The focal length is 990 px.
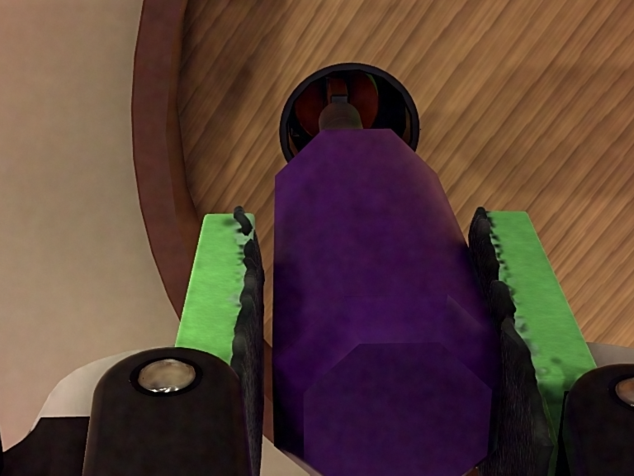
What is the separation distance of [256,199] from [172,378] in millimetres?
113

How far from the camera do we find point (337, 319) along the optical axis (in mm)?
95

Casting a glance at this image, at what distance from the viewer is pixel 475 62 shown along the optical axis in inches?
7.07

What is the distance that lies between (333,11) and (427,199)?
0.06 metres

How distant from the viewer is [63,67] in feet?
0.75

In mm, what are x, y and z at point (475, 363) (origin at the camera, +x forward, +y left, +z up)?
(95, -15, -12)

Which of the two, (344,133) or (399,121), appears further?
(399,121)

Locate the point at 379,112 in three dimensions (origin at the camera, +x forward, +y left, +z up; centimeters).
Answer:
(21.1, -1.3, 2.6)

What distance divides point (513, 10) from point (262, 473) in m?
0.15

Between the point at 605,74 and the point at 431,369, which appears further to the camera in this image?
the point at 605,74

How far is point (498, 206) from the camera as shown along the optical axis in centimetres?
19.1

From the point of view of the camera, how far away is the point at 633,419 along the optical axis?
77 mm

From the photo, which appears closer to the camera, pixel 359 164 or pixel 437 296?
pixel 437 296

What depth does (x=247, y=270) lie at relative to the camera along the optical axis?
10.5cm

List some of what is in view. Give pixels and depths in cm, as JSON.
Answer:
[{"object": "screwdriver", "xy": [385, 391], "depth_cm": 9.5}]

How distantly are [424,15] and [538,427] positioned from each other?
108 mm

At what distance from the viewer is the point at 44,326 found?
25.5 cm

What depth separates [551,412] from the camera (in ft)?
0.29
